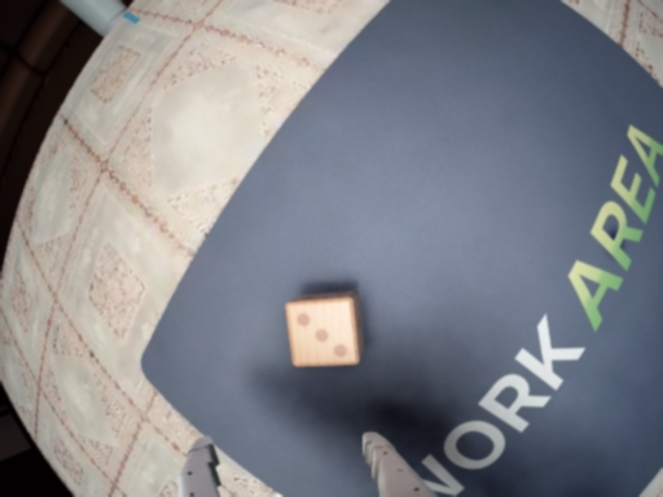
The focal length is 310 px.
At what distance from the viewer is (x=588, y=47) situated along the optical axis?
12.8cm

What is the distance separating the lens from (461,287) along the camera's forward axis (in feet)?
0.471

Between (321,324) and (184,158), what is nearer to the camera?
(321,324)

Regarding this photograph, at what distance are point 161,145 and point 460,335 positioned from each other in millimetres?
218

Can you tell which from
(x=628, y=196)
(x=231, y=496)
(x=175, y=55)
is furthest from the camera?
(x=175, y=55)

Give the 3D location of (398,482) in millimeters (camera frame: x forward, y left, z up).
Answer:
(74, -20, -71)

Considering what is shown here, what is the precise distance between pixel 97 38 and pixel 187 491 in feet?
6.437

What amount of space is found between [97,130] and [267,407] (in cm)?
25.5

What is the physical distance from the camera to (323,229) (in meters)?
0.157

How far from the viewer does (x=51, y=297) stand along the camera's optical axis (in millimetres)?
206

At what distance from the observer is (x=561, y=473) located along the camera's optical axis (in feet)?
0.405

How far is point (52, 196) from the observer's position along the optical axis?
0.210m

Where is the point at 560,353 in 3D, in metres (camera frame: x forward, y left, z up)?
(0.131, -0.125, -0.058)

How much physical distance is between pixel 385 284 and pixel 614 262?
0.138 meters

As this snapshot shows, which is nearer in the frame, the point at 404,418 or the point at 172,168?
the point at 404,418

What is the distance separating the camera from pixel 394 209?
151mm

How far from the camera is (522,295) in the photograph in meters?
0.137
